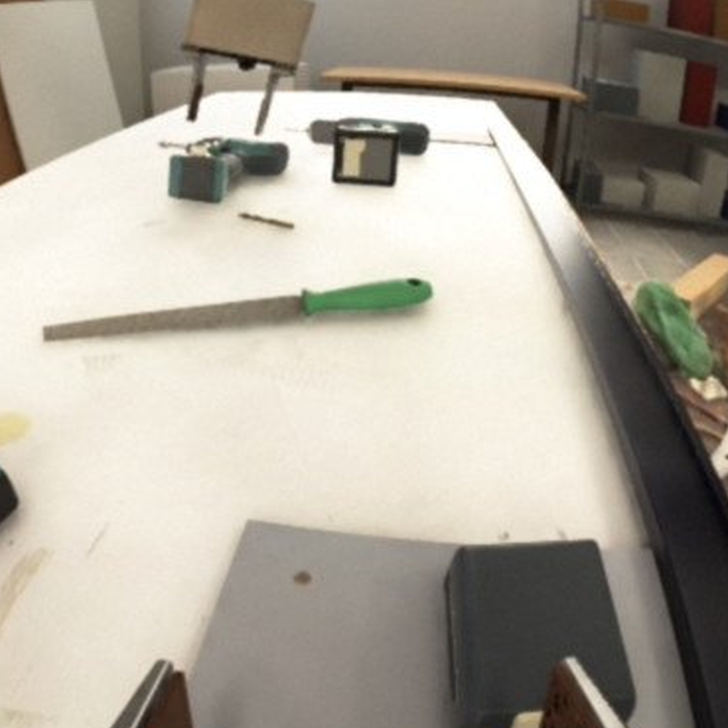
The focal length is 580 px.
* **distance camera to the spot at pixel (255, 259):** 53.1 centimetres.
* **direct distance the green handled file at pixel (367, 291)–the teal impact driver at pixel (257, 158):** 42.1 centimetres.
* **the teal impact driver at pixel (257, 158) distance from viewpoint:** 75.5 centimetres.
* **shallower of the spot at pixel (139, 502) and the green handled file at pixel (367, 291):** The spot at pixel (139, 502).
* **distance camera to the spot at pixel (259, 618):** 21.7 centimetres.
* **depth reading for the spot at pixel (245, 480):** 29.4 centimetres.
* **the spot at pixel (233, 464) distance from lens:** 30.3 centimetres.
